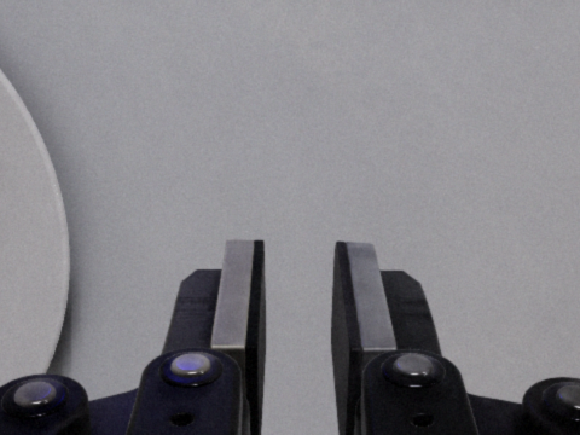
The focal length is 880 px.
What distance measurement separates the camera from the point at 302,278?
0.971 ft

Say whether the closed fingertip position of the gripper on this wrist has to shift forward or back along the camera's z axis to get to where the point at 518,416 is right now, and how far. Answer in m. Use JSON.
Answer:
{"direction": "back", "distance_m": 0.045}

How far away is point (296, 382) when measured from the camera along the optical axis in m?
0.304

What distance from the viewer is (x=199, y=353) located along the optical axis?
109 millimetres

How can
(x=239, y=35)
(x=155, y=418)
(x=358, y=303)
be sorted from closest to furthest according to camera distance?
(x=155, y=418)
(x=358, y=303)
(x=239, y=35)

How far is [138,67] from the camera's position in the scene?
28.2 cm

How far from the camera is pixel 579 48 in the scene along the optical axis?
27.9 cm

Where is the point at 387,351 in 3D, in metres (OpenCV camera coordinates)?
(0.013, 0.017, 0.115)

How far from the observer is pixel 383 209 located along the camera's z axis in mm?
290

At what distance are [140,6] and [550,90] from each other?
0.436 ft

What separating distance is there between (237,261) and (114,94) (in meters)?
0.160

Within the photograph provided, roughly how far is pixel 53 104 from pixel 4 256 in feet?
0.169

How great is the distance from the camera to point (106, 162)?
0.289m

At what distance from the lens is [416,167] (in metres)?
0.287

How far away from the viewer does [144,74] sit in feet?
0.927

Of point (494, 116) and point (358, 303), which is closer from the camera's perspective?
point (358, 303)

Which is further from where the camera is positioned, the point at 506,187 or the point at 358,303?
the point at 506,187

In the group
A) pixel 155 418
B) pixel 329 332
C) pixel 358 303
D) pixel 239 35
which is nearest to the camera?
pixel 155 418

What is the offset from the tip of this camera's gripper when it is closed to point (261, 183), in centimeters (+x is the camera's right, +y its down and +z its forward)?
(-1.0, -2.4, 13.6)

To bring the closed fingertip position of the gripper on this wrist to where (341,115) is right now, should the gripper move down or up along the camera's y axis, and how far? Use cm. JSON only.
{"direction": "up", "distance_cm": 4.6}

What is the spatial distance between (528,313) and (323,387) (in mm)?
74

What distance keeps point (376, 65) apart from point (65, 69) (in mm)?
100

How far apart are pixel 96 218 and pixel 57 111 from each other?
3.7 centimetres

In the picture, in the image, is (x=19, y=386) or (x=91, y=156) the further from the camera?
(x=91, y=156)

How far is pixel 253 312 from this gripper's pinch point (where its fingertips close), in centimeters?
2.9

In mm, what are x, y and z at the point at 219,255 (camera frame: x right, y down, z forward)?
(-24, 13, 295)

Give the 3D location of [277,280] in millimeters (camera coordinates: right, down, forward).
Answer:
(-4, 21, 296)
